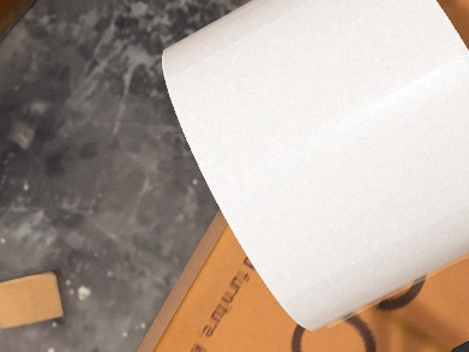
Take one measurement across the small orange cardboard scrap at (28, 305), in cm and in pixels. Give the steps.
Actual size ≈ 7.9 cm
Endpoints: (22, 277), (32, 323)
Apparent size = √((32 − 22)² + (323 − 277)²) = 47 px
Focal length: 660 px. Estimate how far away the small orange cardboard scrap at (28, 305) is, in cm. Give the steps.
Distance = focal length × actual size ÷ apparent size = 660 × 7.9 ÷ 47 = 110.9 cm
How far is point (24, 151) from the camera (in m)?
1.162
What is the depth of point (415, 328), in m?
0.344
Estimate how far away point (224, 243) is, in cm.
38.9
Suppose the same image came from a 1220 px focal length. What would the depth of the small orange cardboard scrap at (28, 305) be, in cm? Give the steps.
Distance = focal length × actual size ÷ apparent size = 1220 × 7.9 ÷ 47 = 205.1 cm
